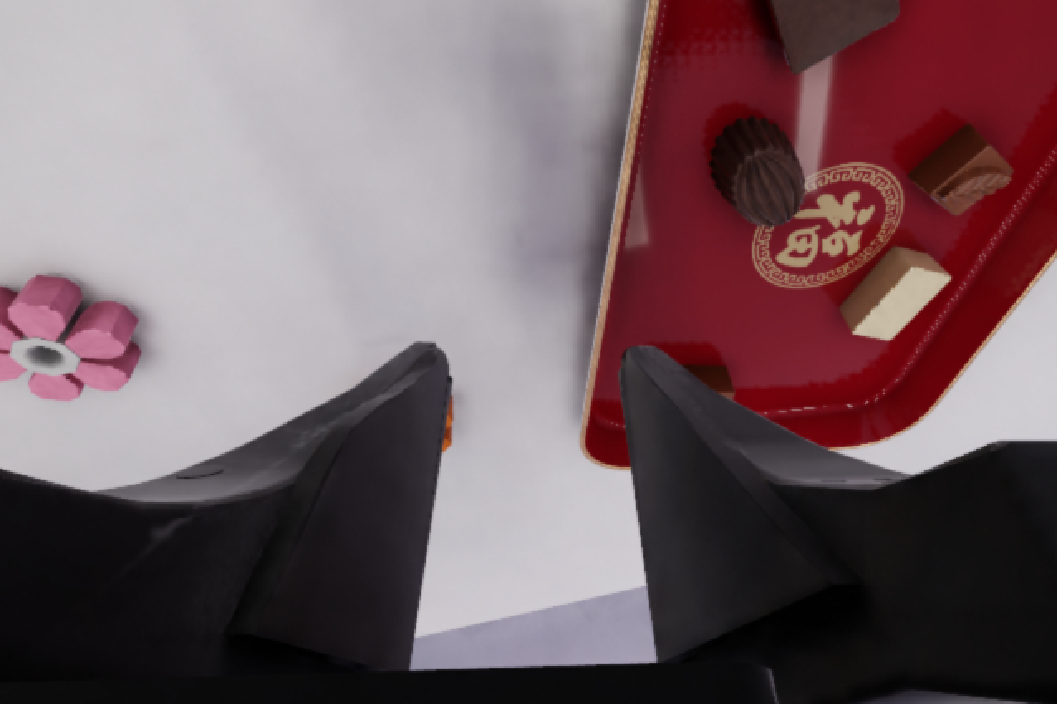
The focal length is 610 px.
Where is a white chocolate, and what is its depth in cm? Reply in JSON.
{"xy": [908, 277], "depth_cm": 22.4}
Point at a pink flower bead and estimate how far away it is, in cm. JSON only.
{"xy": [67, 348], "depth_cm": 18.8}
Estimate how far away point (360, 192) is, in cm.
18.3
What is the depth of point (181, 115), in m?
0.159
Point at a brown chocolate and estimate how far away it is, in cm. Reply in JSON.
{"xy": [970, 179], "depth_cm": 19.3}
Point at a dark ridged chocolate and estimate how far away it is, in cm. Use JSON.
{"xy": [754, 171], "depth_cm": 17.6}
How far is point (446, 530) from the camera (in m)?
0.336
